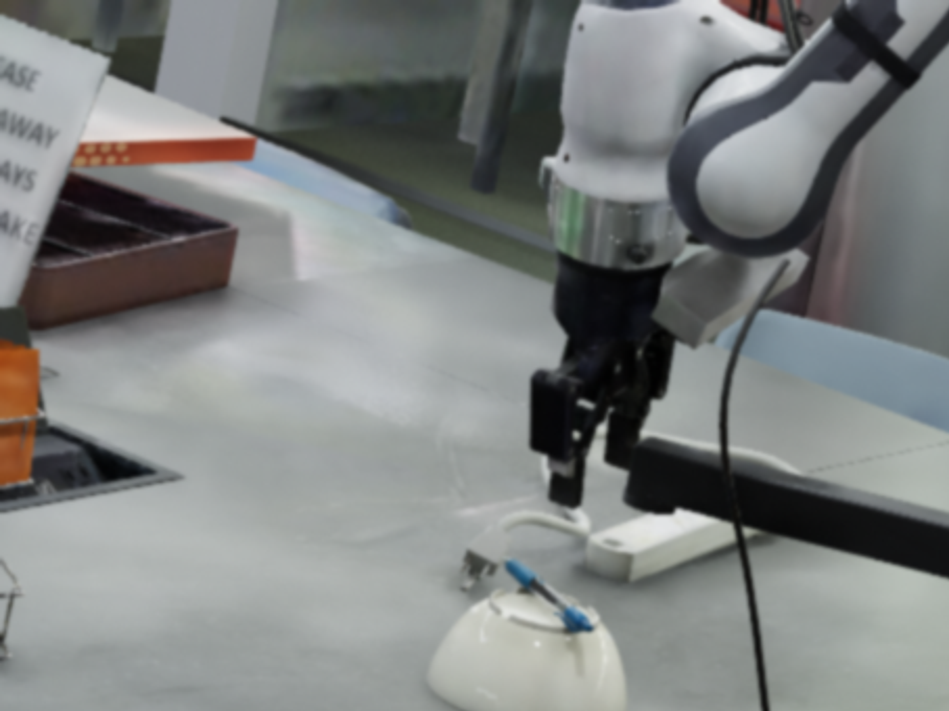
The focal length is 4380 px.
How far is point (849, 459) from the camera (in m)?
3.544
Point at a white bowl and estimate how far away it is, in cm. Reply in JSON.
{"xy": [498, 678], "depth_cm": 276.6}
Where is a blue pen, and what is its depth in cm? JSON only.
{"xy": [565, 607], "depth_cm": 278.0}
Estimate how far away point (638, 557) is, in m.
3.101
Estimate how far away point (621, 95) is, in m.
2.700
